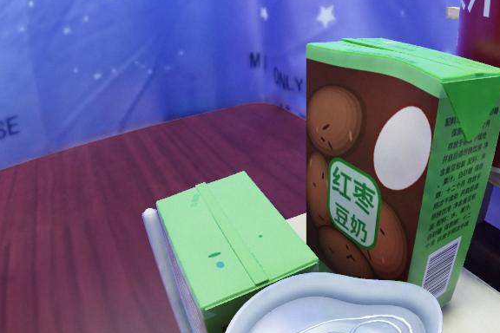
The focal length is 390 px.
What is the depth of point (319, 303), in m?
0.099
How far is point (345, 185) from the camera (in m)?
0.141
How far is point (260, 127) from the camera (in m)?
0.507
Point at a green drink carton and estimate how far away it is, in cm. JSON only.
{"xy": [428, 127], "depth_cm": 10.3}
